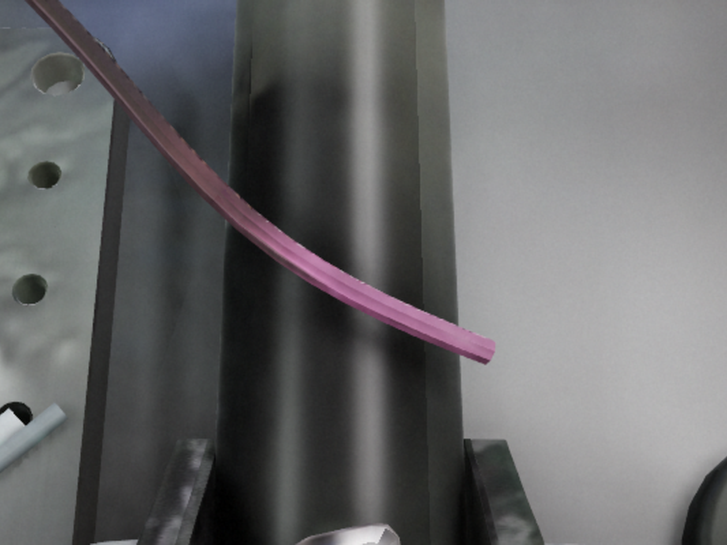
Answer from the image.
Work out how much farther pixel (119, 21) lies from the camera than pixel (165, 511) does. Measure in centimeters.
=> Roughly 9.8 centimetres.
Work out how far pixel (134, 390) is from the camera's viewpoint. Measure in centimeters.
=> It's about 18.8 centimetres away.
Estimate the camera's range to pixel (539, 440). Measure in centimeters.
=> Maybe 18.9 centimetres.
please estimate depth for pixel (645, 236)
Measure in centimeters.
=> The camera is 21.2 centimetres from pixel (645, 236).
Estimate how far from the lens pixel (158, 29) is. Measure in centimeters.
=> That's 22.9 centimetres.
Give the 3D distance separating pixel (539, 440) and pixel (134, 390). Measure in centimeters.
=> roughly 8.0 centimetres
